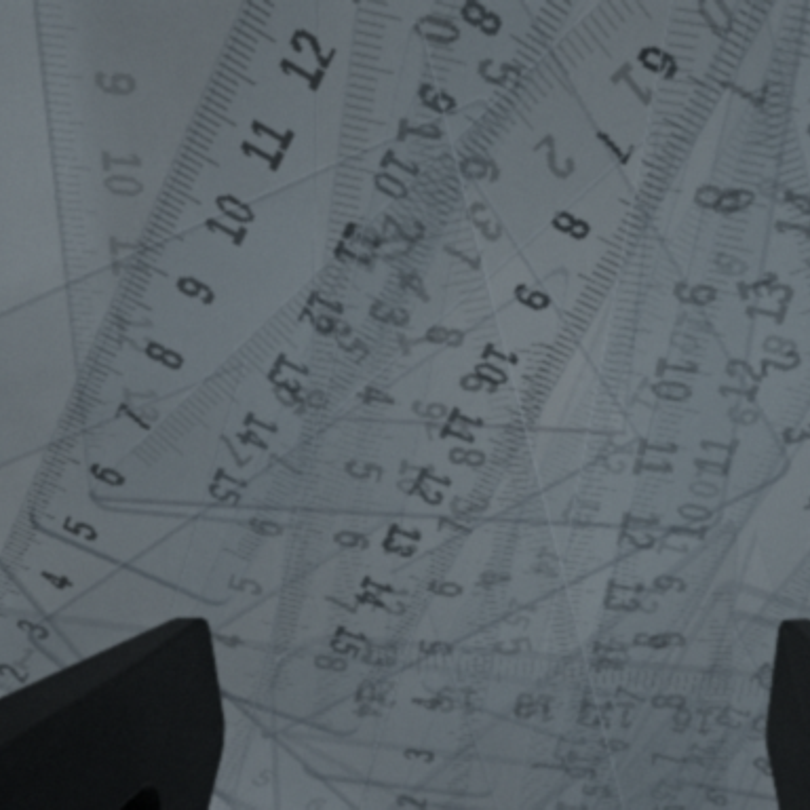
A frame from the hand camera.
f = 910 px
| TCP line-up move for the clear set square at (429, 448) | Left 0.7 centimeters; up 1.5 centimeters. |
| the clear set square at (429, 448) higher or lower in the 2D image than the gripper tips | Higher. |
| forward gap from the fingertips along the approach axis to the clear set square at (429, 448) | 1.9 centimeters. |
